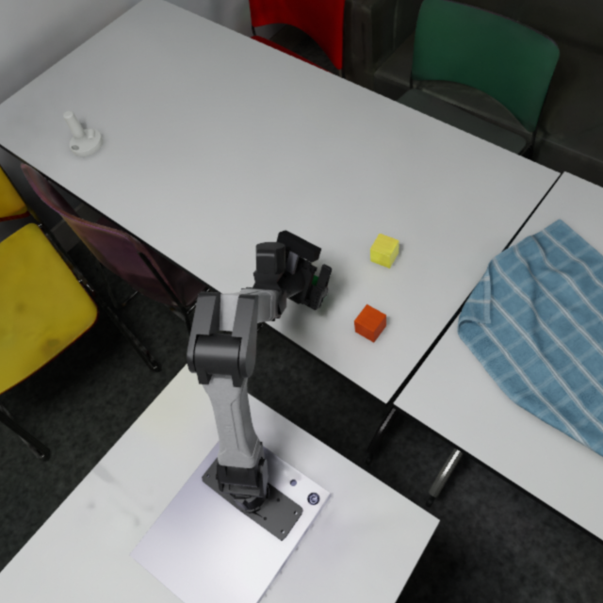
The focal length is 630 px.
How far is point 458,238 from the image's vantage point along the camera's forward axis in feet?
4.879

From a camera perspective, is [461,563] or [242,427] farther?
[461,563]

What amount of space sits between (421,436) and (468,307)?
0.759 meters

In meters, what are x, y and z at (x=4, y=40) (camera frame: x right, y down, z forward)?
(-0.909, -0.797, 1.935)

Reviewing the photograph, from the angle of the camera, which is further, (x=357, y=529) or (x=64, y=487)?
(x=64, y=487)

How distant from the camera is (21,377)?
67.69 inches

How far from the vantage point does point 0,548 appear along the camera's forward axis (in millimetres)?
1976

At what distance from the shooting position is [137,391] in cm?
220.1

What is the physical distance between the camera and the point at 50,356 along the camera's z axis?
1743mm

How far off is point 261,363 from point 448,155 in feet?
3.198

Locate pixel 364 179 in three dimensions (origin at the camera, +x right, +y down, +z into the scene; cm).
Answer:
(16.1, -31.3, 161.5)

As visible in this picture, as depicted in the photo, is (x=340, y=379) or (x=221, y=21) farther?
(x=221, y=21)

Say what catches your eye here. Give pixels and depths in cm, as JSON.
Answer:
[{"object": "green chair", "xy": [484, 49], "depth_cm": 192.8}, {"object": "blue towel", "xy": [564, 344], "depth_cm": 131.6}, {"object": "yellow block", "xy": [382, 245], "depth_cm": 144.0}, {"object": "mauve chair", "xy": [143, 273], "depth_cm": 173.2}, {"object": "yellow chair", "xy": [46, 307], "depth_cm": 181.0}, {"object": "red block", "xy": [373, 323], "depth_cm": 133.9}]

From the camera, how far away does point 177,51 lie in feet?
6.481

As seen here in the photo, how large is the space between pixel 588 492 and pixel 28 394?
1838 mm

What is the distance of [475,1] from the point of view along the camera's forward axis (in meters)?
2.434

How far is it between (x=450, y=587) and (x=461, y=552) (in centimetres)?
9.9

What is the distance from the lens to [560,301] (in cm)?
136.4
